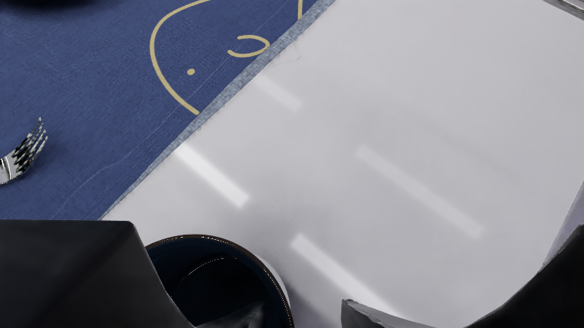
how far ahead of the gripper tips is the fork along its axis
1. 0.203 m 2. 0.109 m
-> 2. 0.109 m
What lateral offset separates the fork from the gripper's fingertips?
1. left by 0.230 m 2. right by 0.230 m
-> 1. left by 0.230 m
In the wrist image, what vertical offset does the fork have from the end effector's pointing axis (meters)?
-> Up by 0.011 m
Sideways adjustment for point 468,203?
1. left by 0.128 m 2. right by 0.128 m
-> 2. right by 0.128 m
How far forward of the tool tip is point 244,287, along the tool axis?
1. 0.051 m 2. 0.106 m 3. 0.036 m 4. 0.074 m
-> 1. 0.051 m
